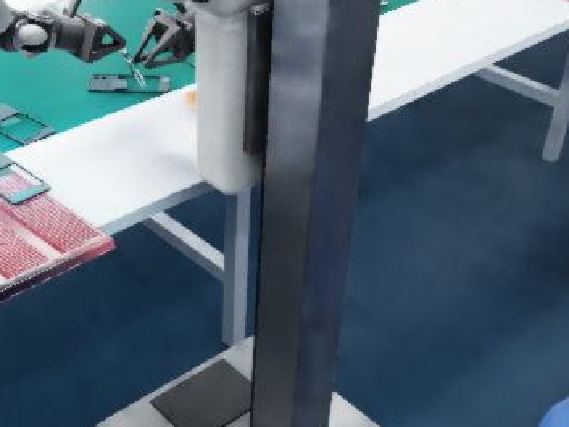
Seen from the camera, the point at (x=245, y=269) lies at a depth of 2.11 meters.
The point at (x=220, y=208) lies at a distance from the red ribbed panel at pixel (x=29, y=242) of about 1.47 meters.
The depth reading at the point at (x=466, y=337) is 2.32 meters.
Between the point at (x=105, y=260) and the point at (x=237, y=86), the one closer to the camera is the point at (x=237, y=86).
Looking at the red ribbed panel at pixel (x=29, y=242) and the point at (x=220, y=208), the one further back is the point at (x=220, y=208).
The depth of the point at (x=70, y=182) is 1.45 meters.
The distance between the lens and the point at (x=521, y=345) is 2.31 meters.
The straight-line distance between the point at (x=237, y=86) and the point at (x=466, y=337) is 1.30 meters.
